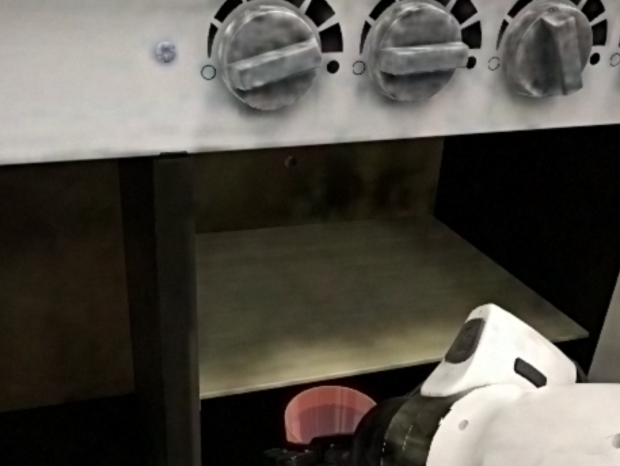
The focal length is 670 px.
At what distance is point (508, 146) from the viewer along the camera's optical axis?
564 mm

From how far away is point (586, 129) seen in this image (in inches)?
18.79

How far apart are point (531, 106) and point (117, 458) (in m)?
0.455

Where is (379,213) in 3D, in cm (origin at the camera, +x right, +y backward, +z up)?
(6.8, -67.0, 1.9)

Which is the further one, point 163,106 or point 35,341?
point 35,341

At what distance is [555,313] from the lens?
1.687 ft

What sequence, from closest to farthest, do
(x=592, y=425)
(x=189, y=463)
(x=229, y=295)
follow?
(x=592, y=425)
(x=189, y=463)
(x=229, y=295)

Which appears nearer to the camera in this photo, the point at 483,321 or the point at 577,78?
the point at 577,78

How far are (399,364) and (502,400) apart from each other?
141 mm

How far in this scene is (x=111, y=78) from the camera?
280 millimetres

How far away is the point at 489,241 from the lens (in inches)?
23.67

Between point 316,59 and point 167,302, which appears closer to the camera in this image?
point 316,59

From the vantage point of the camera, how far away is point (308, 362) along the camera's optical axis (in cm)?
43.9

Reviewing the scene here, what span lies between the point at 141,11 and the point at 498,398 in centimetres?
23.1

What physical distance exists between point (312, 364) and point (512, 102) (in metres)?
0.203

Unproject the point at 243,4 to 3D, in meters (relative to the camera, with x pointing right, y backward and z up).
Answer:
(-0.029, -0.286, 0.097)

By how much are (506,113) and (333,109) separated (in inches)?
3.74

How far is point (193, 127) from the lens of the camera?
0.301 metres

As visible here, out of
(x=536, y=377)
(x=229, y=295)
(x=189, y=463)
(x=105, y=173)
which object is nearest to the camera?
(x=536, y=377)

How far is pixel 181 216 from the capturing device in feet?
1.034

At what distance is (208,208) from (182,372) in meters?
0.274

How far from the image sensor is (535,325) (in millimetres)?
496

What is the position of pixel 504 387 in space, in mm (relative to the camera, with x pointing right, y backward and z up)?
(92, -323, -74)
